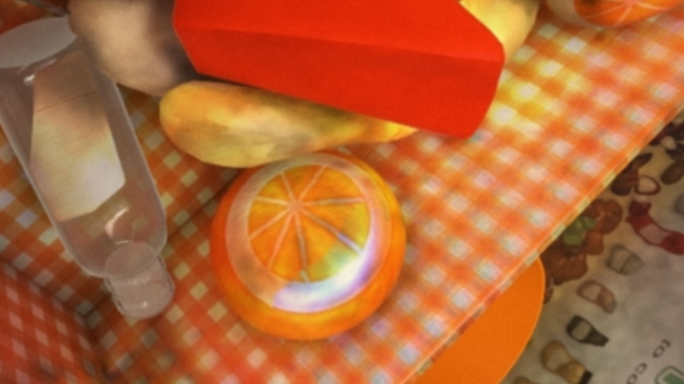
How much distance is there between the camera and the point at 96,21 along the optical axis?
0.184m

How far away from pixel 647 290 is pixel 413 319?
11.0cm

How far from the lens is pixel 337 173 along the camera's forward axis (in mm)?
211

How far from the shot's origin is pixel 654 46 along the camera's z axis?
238 millimetres

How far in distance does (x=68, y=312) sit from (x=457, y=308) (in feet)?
0.409

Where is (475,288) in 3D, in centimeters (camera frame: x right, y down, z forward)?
(3.7, 2.7, 21.6)

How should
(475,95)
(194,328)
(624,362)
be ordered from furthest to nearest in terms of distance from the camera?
1. (624,362)
2. (194,328)
3. (475,95)

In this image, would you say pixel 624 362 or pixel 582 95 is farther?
pixel 624 362

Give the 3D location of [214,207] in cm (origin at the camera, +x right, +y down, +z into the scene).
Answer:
(-4.3, 0.5, 26.2)

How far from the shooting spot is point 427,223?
9.11 inches

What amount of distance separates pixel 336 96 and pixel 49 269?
0.121 meters

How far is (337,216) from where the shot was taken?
0.668ft

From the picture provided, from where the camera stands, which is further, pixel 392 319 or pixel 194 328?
pixel 194 328

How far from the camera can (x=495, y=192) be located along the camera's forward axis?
0.753 ft

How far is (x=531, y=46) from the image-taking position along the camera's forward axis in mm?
253

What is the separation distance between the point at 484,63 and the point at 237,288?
0.090 meters

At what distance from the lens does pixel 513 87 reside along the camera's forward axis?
0.247m
